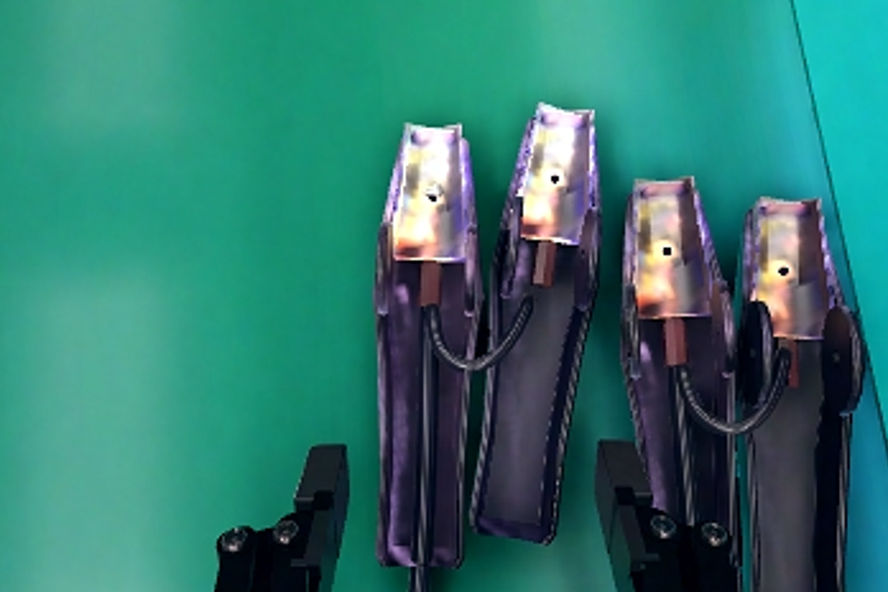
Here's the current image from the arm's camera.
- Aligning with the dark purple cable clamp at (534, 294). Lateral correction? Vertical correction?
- right: 0.7 inches, up: 0.8 inches
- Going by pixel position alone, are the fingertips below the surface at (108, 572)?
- no
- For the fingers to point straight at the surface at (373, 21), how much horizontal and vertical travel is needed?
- left: 1.2 inches, up: 3.5 inches
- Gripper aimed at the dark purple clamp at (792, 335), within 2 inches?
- no
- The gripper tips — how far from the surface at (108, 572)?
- 4.2 inches
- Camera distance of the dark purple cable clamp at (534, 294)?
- 8.4 inches
